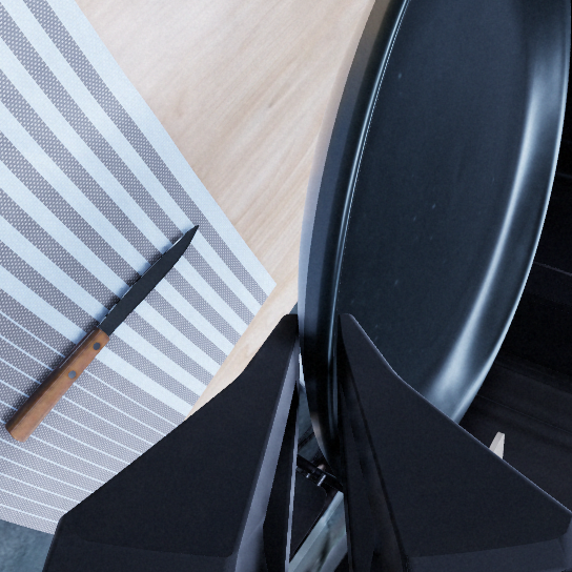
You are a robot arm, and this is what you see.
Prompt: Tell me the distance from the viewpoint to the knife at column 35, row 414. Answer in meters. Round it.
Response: 0.32 m

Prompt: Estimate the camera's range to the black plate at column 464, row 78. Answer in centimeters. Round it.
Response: 15 cm

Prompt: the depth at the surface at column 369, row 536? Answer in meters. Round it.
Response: 0.09 m

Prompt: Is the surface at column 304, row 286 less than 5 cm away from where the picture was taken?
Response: No

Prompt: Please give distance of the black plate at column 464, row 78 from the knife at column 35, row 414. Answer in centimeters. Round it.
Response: 32 cm

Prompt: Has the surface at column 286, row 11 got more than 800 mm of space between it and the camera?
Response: No

